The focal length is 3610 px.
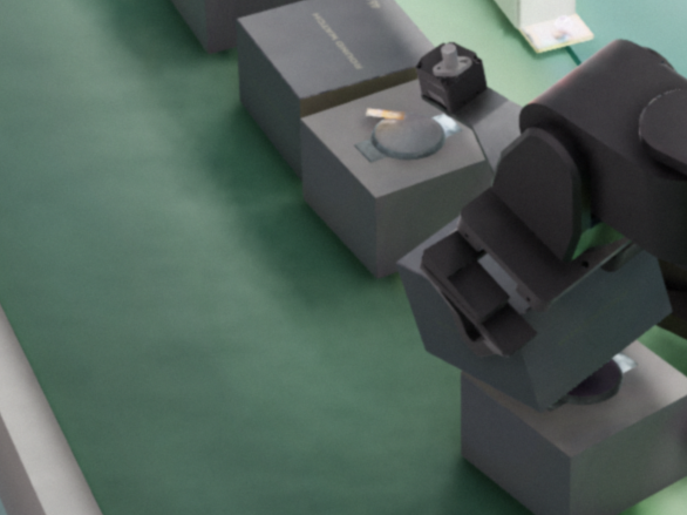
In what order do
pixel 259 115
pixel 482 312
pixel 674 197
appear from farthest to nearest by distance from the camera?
pixel 259 115 → pixel 482 312 → pixel 674 197

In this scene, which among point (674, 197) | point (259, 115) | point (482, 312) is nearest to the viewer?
point (674, 197)

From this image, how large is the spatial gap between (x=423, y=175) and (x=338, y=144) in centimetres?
5.8

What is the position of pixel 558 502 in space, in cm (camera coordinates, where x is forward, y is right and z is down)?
(188.3, 11.2, 12.8)

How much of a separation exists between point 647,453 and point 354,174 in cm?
26.6

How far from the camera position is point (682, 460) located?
6.298 ft

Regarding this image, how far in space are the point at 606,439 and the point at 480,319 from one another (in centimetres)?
12.6

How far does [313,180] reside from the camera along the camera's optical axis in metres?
2.110

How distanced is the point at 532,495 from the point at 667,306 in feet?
0.405

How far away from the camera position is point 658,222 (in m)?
1.676

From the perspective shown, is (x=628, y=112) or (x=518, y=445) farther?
(x=518, y=445)

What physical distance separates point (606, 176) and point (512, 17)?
57.9 centimetres

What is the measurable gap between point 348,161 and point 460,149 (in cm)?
6.5

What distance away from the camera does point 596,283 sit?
184.0 centimetres

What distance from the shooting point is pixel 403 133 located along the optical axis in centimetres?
207.8

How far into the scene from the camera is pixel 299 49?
2149 millimetres

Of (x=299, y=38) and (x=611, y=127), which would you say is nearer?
(x=611, y=127)

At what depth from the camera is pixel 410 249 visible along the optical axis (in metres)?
2.072

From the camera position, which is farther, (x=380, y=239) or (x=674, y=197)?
(x=380, y=239)

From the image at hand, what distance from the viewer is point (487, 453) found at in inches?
75.73

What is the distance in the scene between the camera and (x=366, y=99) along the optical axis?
2.112 meters

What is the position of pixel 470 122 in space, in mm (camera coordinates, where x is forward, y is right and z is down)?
(1802, 63, -67)

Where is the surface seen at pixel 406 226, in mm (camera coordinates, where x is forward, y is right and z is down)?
(2060, 36, -17)
